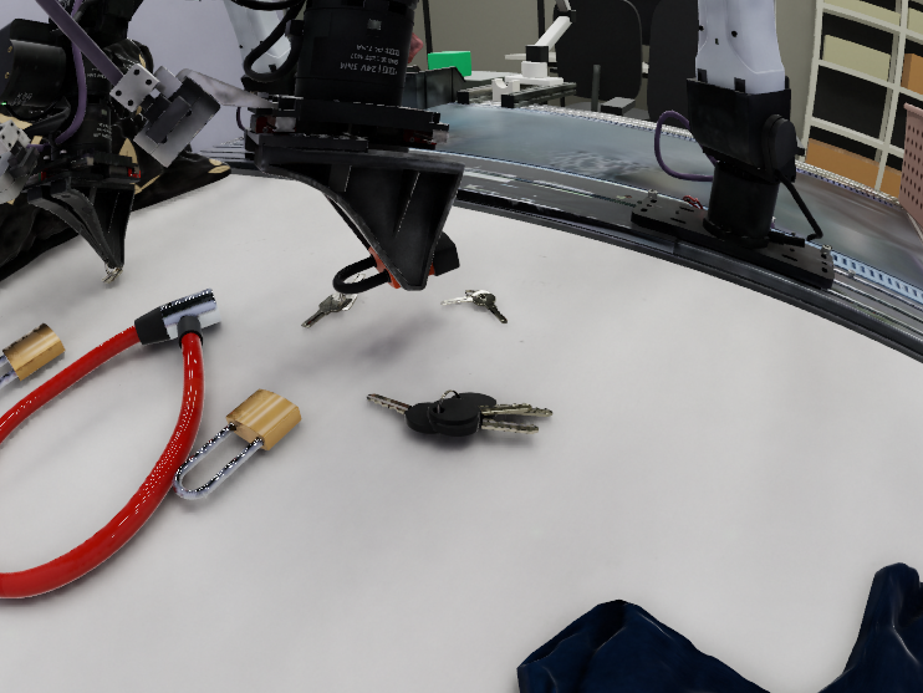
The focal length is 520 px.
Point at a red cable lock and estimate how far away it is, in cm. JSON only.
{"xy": [169, 321], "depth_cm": 33.4}
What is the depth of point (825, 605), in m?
0.155
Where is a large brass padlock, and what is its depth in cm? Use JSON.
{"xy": [36, 340], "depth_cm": 34.6}
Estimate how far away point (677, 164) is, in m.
0.594
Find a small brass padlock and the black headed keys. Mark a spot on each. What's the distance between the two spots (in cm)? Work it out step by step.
Small brass padlock: at (249, 417), depth ≈ 25.6 cm
Black headed keys: at (465, 407), depth ≈ 25.1 cm
Difference in the image plane ≈ 10.8 cm
Depth difference = 25.6 − 25.1 = 0.5 cm
Total distance = √(difference in the image plane² + depth difference²) = √(10.8² + 0.5²) = 10.8 cm
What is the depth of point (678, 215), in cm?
42.3
